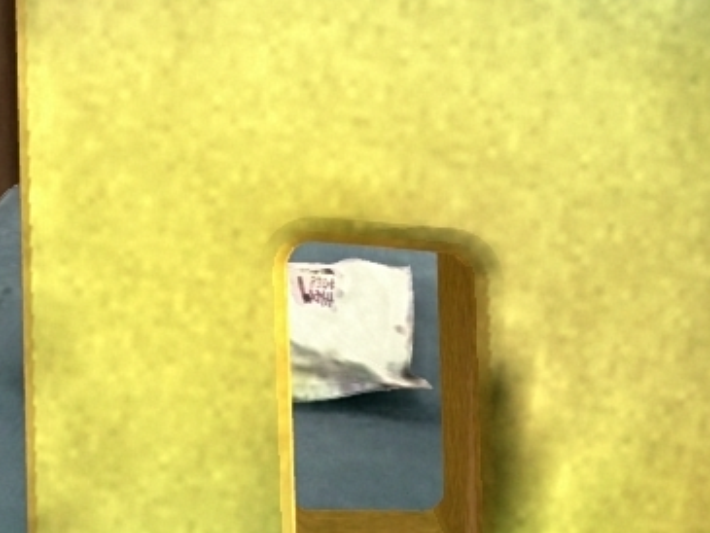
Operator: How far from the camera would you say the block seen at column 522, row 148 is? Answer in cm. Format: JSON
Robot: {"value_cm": 11.5}
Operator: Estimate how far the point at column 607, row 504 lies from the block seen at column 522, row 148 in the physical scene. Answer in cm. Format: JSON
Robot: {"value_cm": 3.7}
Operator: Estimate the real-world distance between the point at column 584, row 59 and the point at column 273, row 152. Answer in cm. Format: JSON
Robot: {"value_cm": 3.1}
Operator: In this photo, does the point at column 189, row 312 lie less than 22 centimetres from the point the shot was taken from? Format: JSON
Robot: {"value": true}
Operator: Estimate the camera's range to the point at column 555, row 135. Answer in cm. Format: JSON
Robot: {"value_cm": 11.5}
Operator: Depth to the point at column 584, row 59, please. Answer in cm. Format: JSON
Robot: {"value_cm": 11.4}
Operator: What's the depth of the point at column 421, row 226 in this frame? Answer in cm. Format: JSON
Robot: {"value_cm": 11.6}
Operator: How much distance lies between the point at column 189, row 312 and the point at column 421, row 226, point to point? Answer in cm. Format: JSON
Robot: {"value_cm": 2.4}
